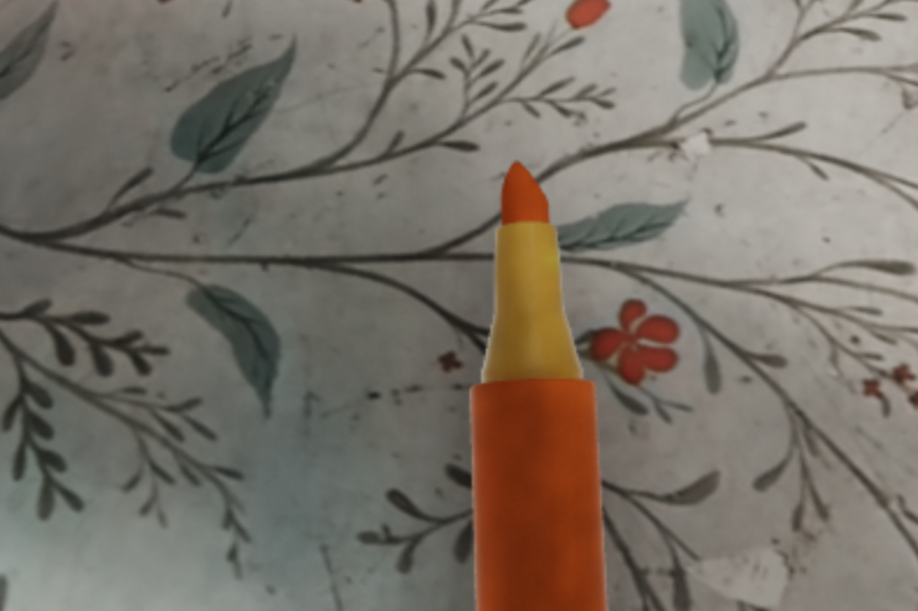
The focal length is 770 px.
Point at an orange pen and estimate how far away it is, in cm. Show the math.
Position in the image: (551, 574)
Edges: (474, 530), (603, 527)
Apparent span = sqrt((603 - 474)**2 + (530 - 527)**2) = 129 px
True span ~ 1.4 cm
Distance = focal length * true span / apparent span = 770 * 1.4 / 129 = 8.4 cm
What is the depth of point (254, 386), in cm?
13.9
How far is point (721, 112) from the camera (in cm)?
15.0
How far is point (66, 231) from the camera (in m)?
0.145
